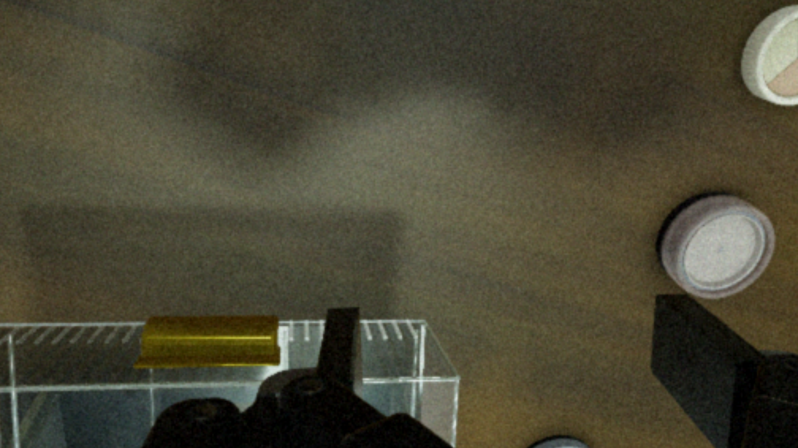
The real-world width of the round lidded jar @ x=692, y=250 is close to 2.2 in.
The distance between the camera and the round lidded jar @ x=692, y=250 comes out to 13.8 in.
